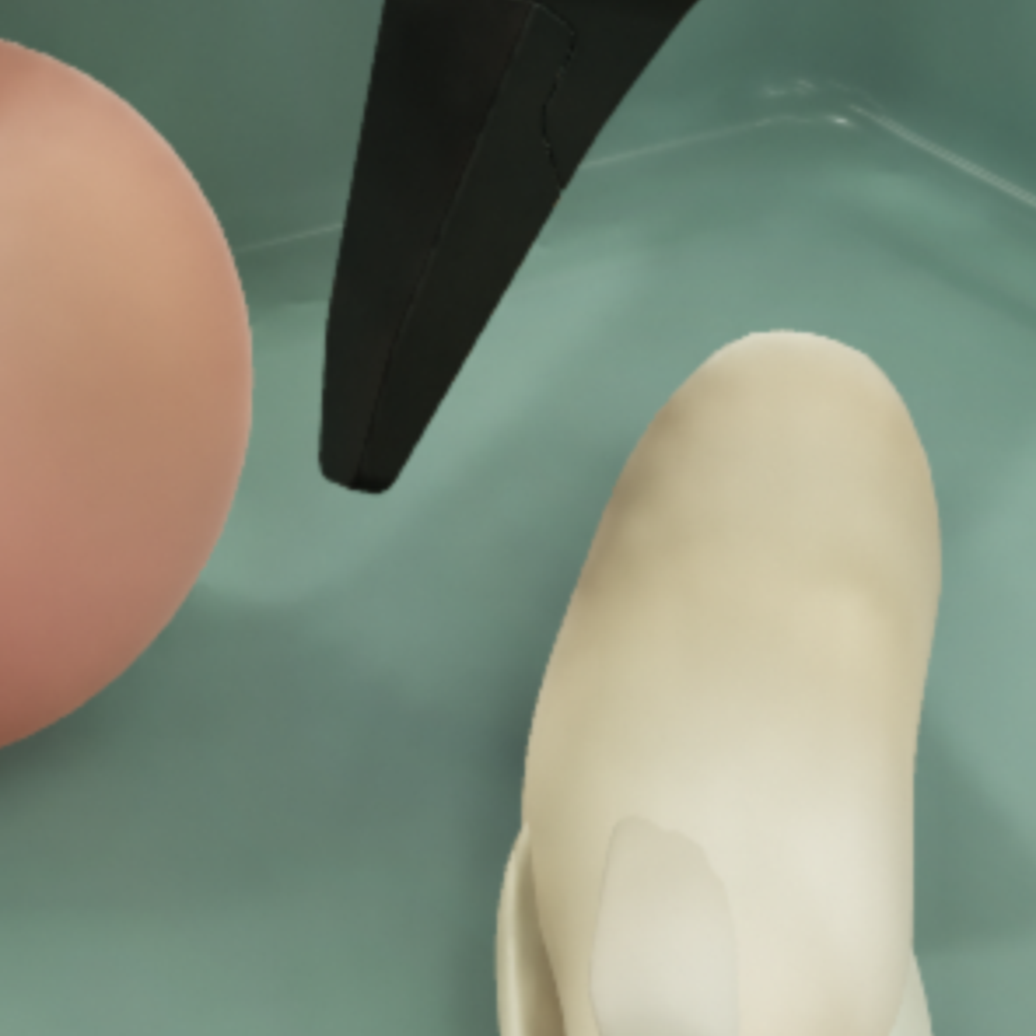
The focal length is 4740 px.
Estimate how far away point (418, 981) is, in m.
0.434
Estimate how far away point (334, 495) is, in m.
0.516
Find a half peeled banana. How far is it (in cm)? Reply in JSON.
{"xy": [666, 1030], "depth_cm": 38.6}
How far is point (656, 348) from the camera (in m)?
0.556
